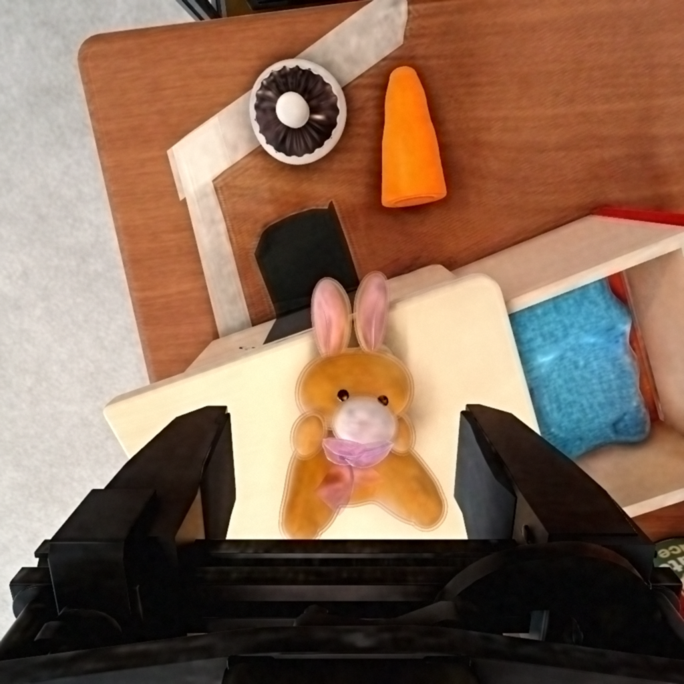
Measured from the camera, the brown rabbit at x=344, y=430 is 0.154 meters away.
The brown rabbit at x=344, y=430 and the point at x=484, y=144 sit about 0.179 meters from each other.
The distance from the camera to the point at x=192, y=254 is 0.279 meters.
